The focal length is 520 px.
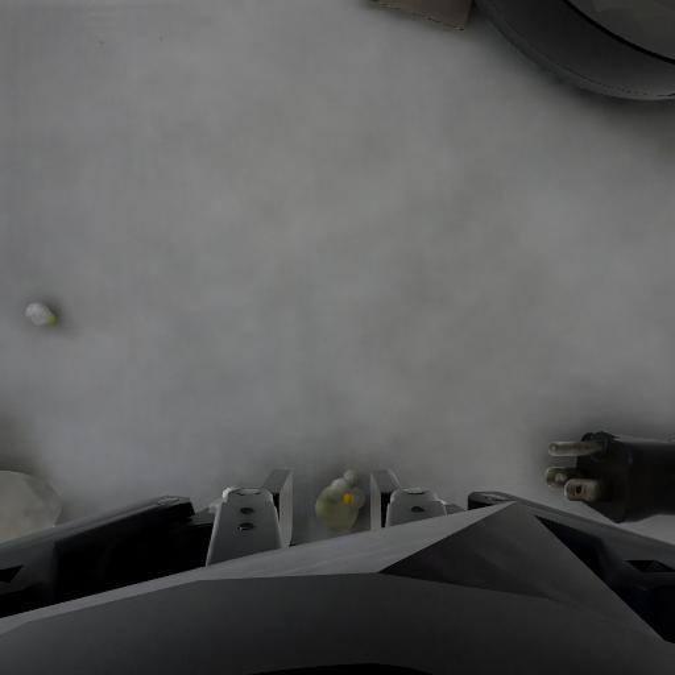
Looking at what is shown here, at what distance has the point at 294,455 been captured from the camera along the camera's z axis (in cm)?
18.5

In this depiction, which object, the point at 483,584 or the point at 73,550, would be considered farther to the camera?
the point at 73,550

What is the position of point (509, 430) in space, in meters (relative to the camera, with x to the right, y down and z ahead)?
(0.062, 0.034, 0.187)

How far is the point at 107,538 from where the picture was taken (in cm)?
10.2

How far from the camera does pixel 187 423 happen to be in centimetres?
18.2

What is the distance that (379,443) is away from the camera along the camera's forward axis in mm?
186

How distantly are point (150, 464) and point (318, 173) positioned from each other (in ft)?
0.384

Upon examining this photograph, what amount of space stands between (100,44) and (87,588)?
0.159 meters

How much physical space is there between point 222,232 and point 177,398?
0.060 meters

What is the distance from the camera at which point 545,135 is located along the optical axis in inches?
6.87

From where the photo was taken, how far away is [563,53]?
0.150 meters

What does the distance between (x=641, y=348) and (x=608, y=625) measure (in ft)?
0.628

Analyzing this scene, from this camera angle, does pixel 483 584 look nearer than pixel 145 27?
Yes

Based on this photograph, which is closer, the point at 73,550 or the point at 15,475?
the point at 73,550

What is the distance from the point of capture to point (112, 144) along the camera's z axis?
16.9cm

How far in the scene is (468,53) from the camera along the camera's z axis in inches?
6.70

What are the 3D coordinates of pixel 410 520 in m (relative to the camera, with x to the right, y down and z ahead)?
(0.013, 0.033, 0.093)

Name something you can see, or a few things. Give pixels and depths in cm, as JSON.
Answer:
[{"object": "black power cord", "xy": [618, 473], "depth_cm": 16.5}, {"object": "popcorn crumb", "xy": [34, 318], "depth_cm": 16.9}]
